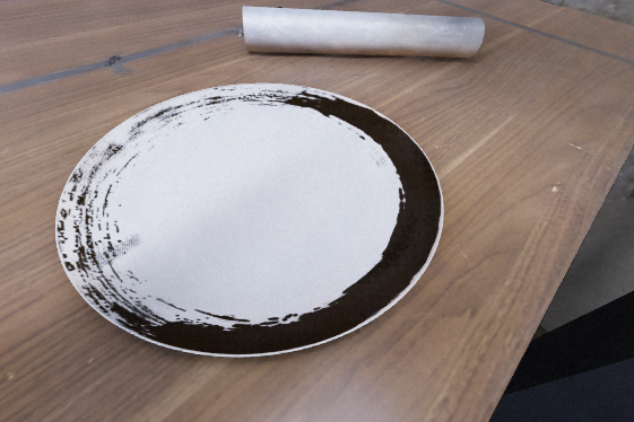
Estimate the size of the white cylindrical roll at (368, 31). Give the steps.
True size ~ 30.3 cm
Edges: (243, 28), (483, 35)
Apparent size = sqrt((483 - 243)**2 + (35 - 28)**2) = 240 px
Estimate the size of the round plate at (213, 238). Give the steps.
True size ~ 24.9 cm
Edges: (55, 220), (443, 220)
Apparent size = 443 - 55 = 388 px
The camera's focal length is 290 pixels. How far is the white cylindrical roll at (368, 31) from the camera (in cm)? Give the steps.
Depth = focal length * true size / apparent size = 290 * 30.3 / 240 = 36.6 cm
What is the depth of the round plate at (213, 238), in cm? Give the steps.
Depth = focal length * true size / apparent size = 290 * 24.9 / 388 = 18.6 cm
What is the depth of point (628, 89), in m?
0.389
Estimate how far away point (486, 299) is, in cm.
18.3
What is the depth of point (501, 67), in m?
0.403
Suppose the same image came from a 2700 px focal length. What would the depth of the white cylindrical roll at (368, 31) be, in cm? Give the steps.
Depth = focal length * true size / apparent size = 2700 * 30.3 / 240 = 340.9 cm
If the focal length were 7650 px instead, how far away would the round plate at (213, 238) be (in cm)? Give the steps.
Depth = focal length * true size / apparent size = 7650 * 24.9 / 388 = 490.9 cm
